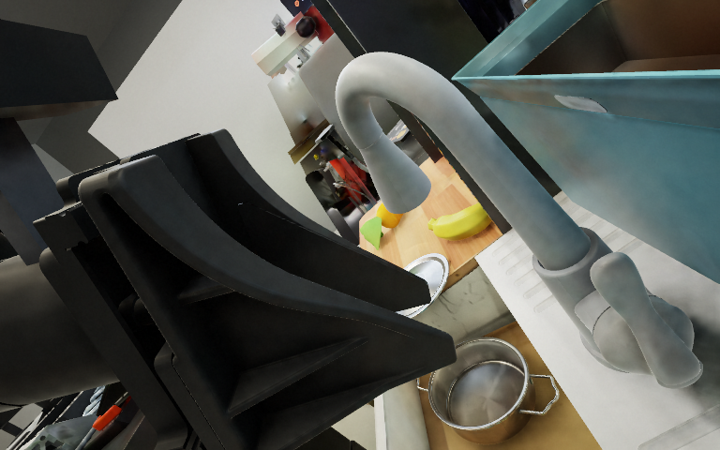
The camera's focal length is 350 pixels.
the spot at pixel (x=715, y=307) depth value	185 millimeters.
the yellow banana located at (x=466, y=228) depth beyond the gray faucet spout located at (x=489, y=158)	232 millimeters.
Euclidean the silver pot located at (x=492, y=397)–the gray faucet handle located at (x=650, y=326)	244 millimeters.
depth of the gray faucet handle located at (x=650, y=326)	133 millimeters.
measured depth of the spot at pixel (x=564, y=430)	283 millimeters.
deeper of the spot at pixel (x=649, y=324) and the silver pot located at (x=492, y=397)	The silver pot located at (x=492, y=397).
